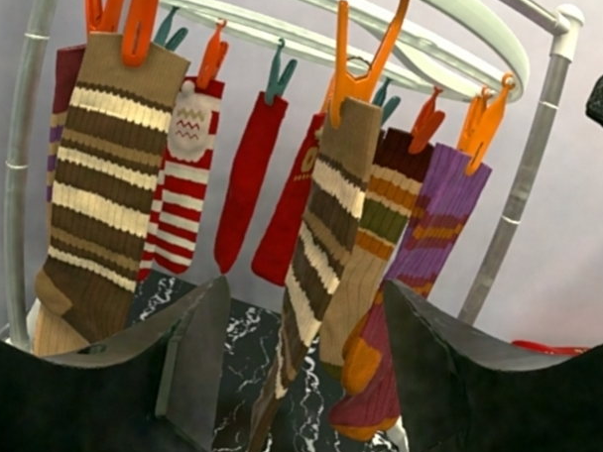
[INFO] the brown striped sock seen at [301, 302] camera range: 0.20 m
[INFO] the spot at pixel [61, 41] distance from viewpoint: 0.41 m
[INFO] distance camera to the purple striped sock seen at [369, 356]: 0.30 m
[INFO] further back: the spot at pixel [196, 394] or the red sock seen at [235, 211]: the red sock seen at [235, 211]
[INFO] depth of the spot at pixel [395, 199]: 0.43 m
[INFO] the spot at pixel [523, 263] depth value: 0.64 m
